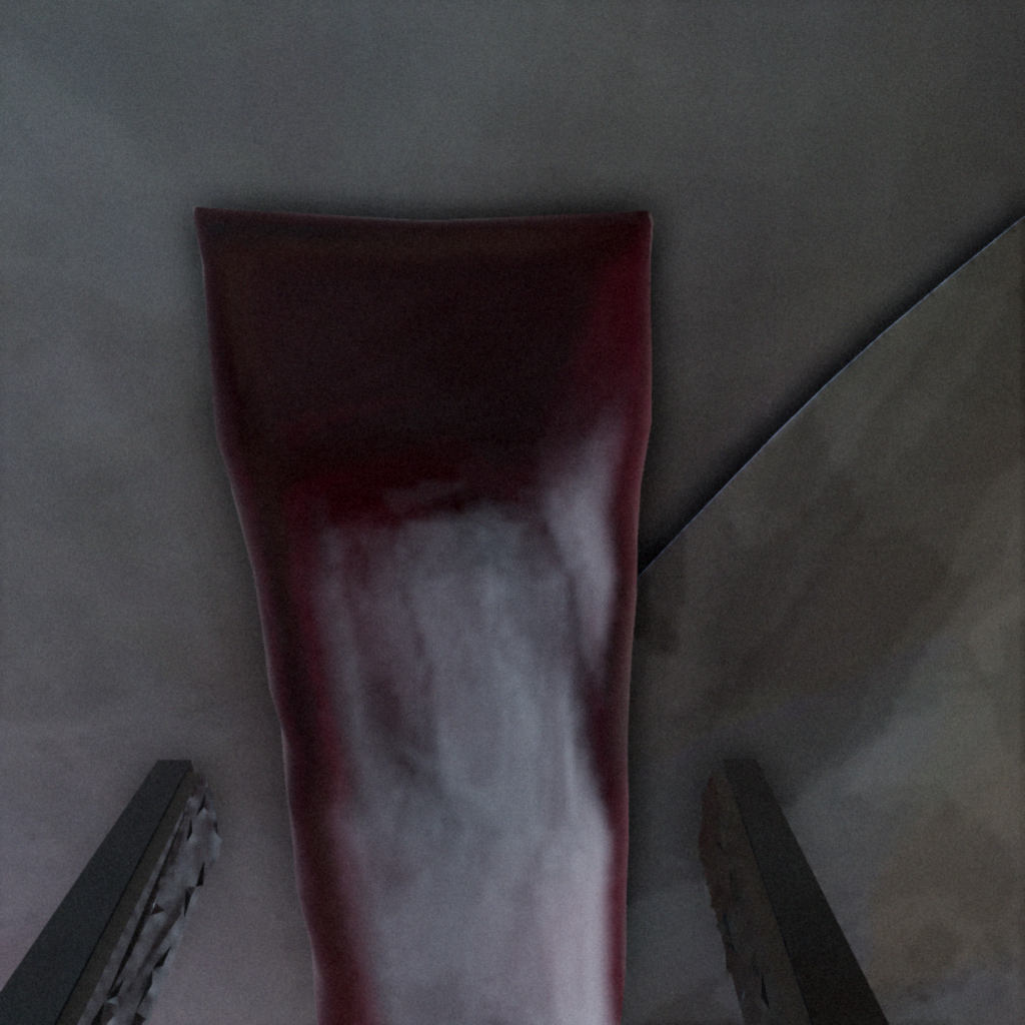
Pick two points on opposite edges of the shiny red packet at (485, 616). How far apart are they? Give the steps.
Actual size ≈ 4.2 cm
Opposite edges: (260, 615), (634, 618)
Apparent size = sqrt((634 - 260)^2 + (618 - 615)^2) = 374 px
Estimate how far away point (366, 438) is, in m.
0.073
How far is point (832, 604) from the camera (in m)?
0.111
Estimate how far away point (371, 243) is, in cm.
7.1
